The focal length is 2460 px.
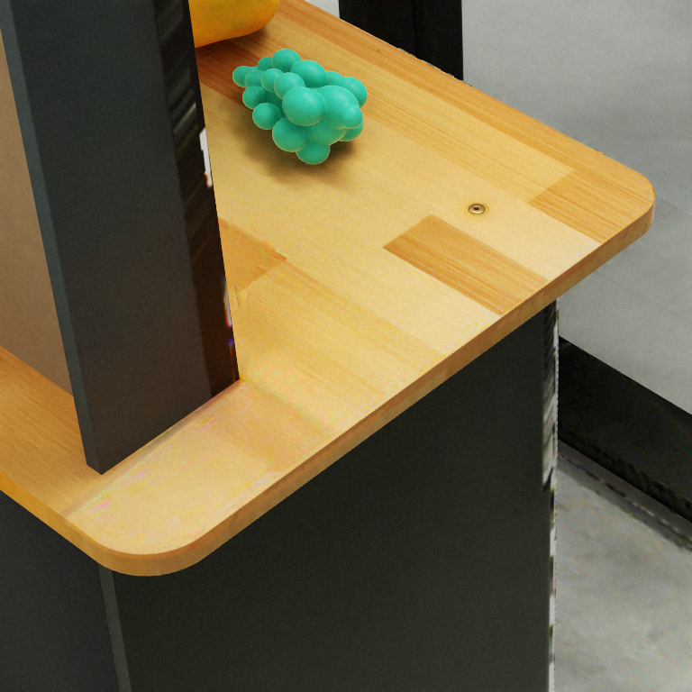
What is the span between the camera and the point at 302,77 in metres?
1.04

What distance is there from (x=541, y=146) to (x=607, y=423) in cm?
66.8

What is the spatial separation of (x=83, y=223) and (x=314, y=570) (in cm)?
25.8

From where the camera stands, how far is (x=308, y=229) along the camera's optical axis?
3.331 feet

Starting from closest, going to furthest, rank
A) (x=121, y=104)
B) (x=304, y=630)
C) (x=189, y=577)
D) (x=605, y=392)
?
(x=121, y=104) < (x=189, y=577) < (x=304, y=630) < (x=605, y=392)

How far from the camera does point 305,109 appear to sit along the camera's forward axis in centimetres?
102.1

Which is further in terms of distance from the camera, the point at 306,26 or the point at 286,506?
the point at 306,26

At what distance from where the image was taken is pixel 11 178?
34.97 inches

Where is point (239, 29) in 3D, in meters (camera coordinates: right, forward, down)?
(-0.047, 1.093, -0.141)

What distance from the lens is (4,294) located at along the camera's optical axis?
3.093 feet

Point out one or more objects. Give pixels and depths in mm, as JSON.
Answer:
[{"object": "teal bumpy toy", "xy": [315, 103], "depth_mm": 1022}]

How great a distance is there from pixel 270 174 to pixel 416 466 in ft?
0.47

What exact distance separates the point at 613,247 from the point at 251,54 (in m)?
0.21

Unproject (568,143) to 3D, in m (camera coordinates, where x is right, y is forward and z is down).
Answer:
(0.095, 1.050, -0.086)

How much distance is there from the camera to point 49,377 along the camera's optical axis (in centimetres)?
95.2

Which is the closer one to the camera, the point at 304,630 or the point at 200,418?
the point at 200,418

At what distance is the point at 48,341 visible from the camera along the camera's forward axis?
936 millimetres

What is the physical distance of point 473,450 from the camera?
1.10 meters
